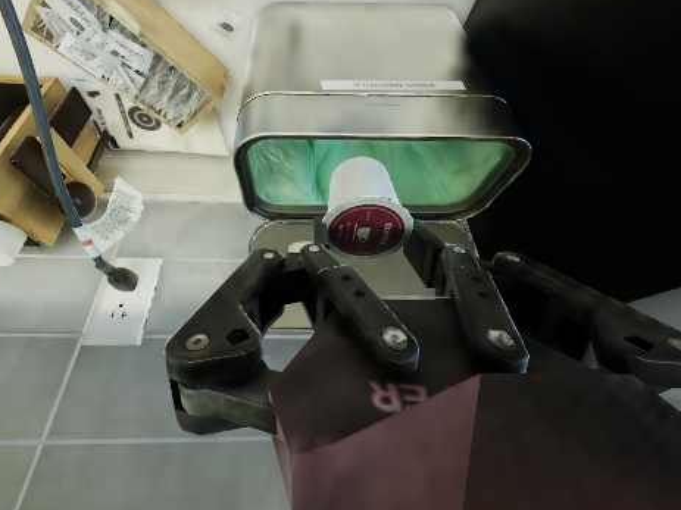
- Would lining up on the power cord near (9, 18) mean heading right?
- no
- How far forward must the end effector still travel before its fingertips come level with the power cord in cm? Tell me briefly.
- Close to 8.5cm.
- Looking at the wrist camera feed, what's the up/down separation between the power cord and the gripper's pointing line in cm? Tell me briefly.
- Should be 12.6cm up.
